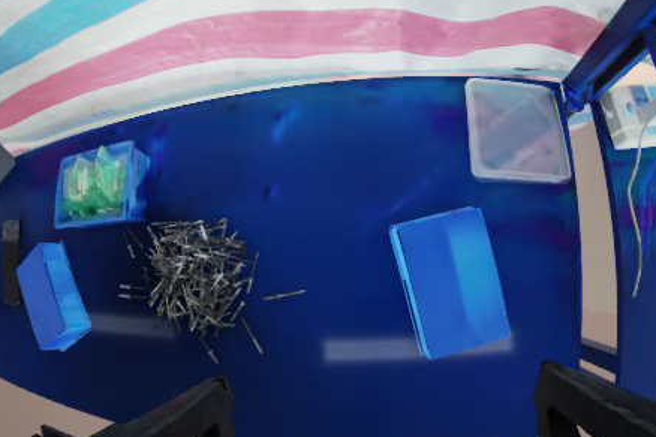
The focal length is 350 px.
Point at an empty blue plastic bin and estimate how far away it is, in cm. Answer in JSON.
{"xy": [451, 310], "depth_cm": 32.5}
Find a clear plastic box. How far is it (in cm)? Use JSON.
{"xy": [536, 151], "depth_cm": 38.0}
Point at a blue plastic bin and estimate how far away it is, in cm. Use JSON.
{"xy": [138, 201], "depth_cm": 36.1}
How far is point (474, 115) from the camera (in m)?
0.38
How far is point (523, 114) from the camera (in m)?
0.38
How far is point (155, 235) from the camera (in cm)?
37.7
